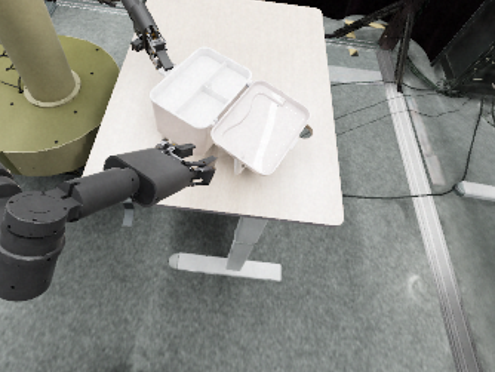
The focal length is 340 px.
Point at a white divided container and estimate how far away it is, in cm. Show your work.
Position in the image: (208, 86)
Endpoints: (178, 65), (225, 107)
Size in the image = sqrt((225 - 178)^2 + (107 - 65)^2) = 63 px
Physical size ≈ 15.4 cm
Distance = focal length * physical size / size in the image = 340 * 15.4 / 63 = 83.1 cm
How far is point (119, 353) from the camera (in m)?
1.111
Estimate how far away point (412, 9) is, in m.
1.827
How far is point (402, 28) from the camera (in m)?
1.943
